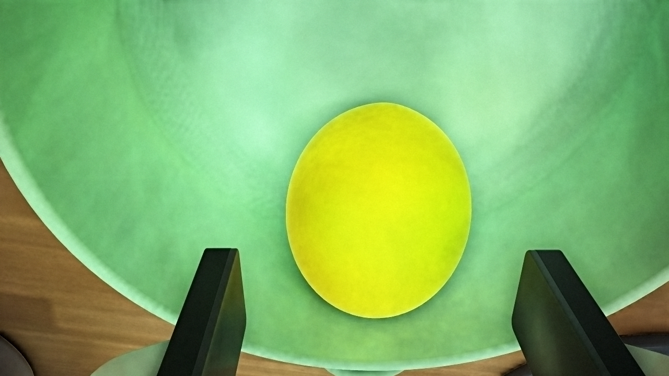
quick check: the yellow ball seen at (360,179) or pixel (505,142) closer to cam? Tell me briefly.
The yellow ball seen at (360,179).
please estimate depth for pixel (94,56)
Report lengths in cm. Tell me briefly.
It's 11.6 centimeters away.
What is the depth value of pixel (245,31), in cm? Tell me briefly.
I'd estimate 13.5 centimeters.
Check whether pixel (350,264) lies at a greater depth than pixel (595,330). (Y/N)
Y.
From this vantage point, how far off is pixel (67,63), in cm? Tell me briefly.
Maybe 10.6 centimeters.
i need the depth for pixel (312,142)
Report lengths in cm. Tell me briefly.
13.0 centimeters or so.
